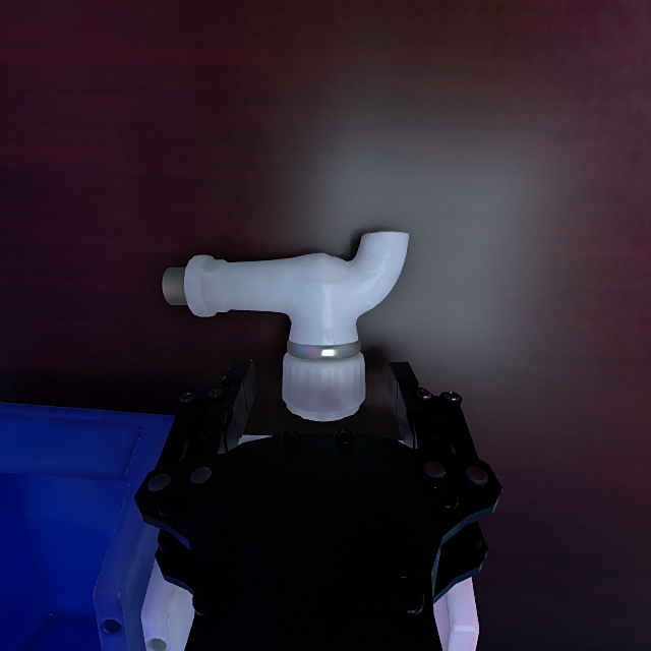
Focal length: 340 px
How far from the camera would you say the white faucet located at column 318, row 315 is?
5.6 inches

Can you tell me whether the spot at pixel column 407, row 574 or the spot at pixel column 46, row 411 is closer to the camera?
the spot at pixel column 407, row 574

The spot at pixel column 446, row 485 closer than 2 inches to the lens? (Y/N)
N

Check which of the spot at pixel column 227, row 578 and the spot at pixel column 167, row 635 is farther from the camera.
the spot at pixel column 167, row 635

